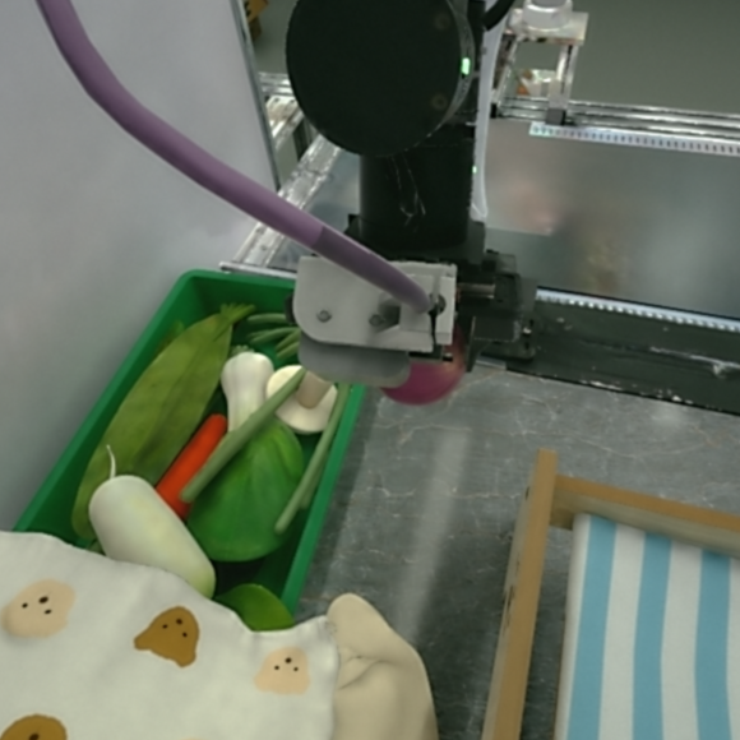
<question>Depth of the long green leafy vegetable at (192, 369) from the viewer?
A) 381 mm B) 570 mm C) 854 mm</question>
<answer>B</answer>
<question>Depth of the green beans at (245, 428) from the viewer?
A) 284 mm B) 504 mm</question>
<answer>B</answer>
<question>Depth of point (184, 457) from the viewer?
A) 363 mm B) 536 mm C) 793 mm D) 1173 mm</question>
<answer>B</answer>
